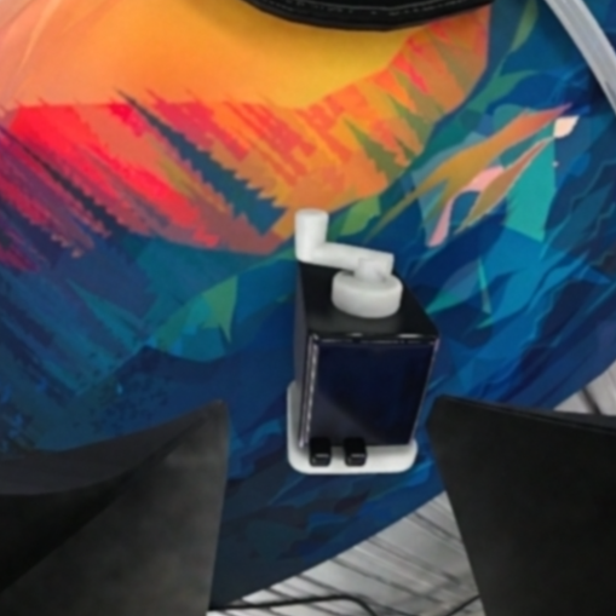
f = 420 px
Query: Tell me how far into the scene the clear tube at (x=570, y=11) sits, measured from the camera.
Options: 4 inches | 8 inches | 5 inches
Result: 5 inches
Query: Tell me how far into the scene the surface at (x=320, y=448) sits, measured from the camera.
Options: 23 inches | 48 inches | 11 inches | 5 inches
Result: 5 inches
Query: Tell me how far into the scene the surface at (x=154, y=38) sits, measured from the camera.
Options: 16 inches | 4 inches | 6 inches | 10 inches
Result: 6 inches
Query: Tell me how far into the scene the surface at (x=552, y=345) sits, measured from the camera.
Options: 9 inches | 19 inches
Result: 9 inches
